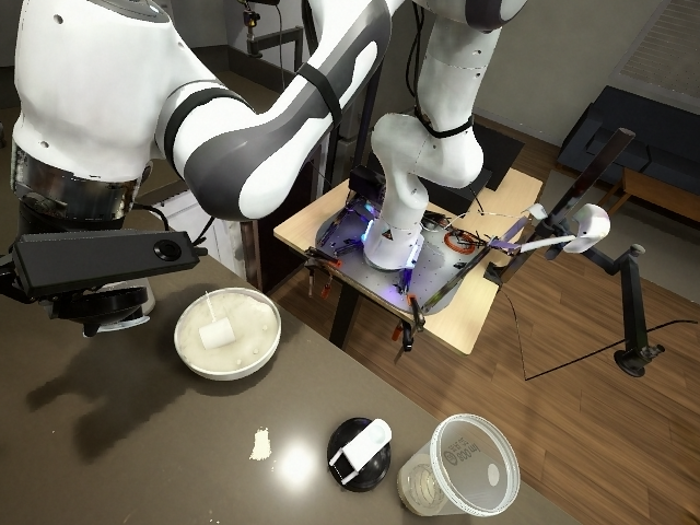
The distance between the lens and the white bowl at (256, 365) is 47.0 centimeters.
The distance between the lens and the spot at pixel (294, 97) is 26.6 centimeters.
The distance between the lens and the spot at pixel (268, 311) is 54.5 centimeters.
